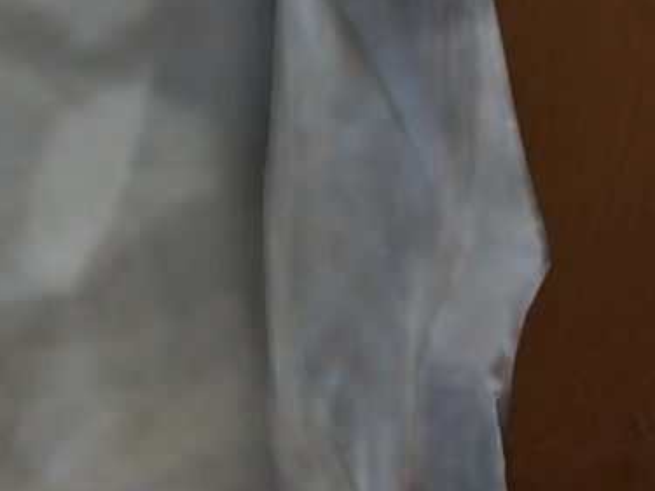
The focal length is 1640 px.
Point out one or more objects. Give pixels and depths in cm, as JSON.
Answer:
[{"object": "white tissue sheet", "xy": [224, 177], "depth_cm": 26.1}]

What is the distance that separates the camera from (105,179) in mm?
258

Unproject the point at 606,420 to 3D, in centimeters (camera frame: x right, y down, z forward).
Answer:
(5.5, 3.4, 33.2)

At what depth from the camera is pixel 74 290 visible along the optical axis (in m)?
0.269

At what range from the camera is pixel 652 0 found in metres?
0.283

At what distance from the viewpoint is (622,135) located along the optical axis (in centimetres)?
29.6

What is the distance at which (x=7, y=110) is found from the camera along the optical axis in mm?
249

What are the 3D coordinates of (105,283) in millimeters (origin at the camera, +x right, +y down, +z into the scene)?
(-36, 6, 269)

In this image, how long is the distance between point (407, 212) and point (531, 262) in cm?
2.1

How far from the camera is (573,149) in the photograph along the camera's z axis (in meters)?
0.294

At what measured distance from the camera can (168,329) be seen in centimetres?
27.5

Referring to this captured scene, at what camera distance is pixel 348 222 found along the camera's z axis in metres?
0.202
